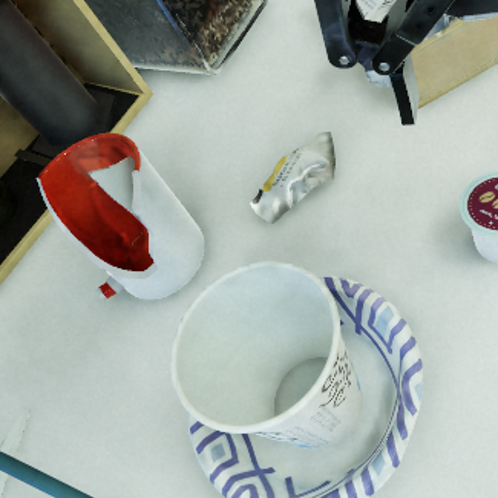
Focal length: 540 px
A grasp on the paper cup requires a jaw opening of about 0.10 m.
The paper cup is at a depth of 0.32 m.
